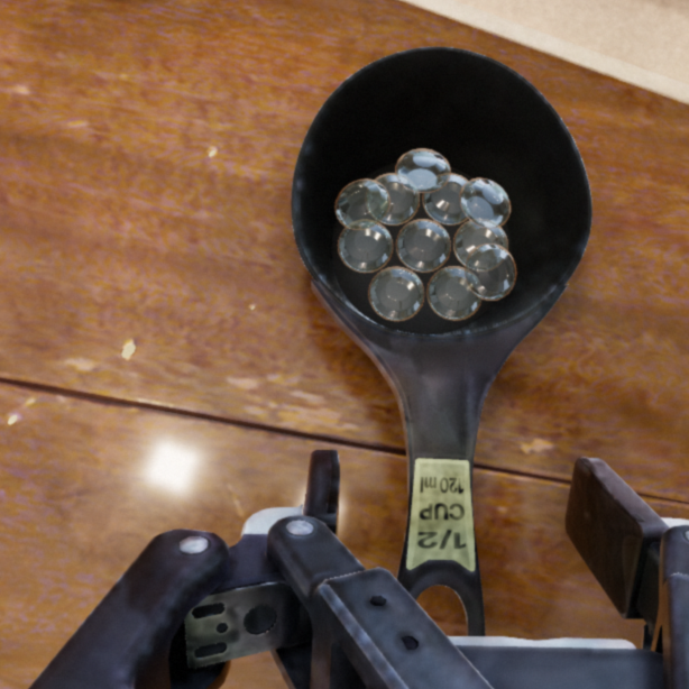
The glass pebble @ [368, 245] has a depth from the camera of 20.3 cm.
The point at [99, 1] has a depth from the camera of 23.5 cm.
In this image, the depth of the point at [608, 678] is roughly 8.3 cm.
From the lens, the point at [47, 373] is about 20.0 cm away.
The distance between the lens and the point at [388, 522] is 19.0 cm.
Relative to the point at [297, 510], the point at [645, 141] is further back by 9.5 cm.
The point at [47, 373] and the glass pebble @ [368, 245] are 10.7 cm apart.
